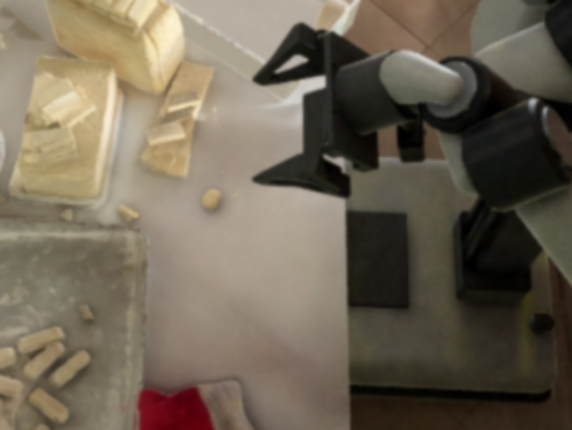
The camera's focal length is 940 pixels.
Query: Find the depth of the wide pale yellow cheese block at (51, 177).
a: 2.18 metres b: 1.24 metres
Result: b: 1.24 metres
Query: How far away from the viewer does the tall pale yellow cheese block at (153, 70) sit?
a: 0.16 metres b: 1.29 metres c: 0.65 metres d: 0.33 metres
Result: b: 1.29 metres
Query: Which one's nearer, point (0, 304) or point (522, 86)?
a: point (522, 86) b: point (0, 304)
Result: a: point (522, 86)
Query: Checking: how far is the wide pale yellow cheese block at (51, 177) from the tall pale yellow cheese block at (153, 70)?
a: 0.20 metres b: 0.36 metres
Result: a: 0.20 metres
Query: please estimate depth for point (569, 260)
a: 1.01 metres b: 0.68 metres c: 0.46 metres
Result: b: 0.68 metres
Query: Looking at this photo, would you say point (401, 325) is nearer to the camera than point (125, 38)?
a: No b: Yes
Result: a: No
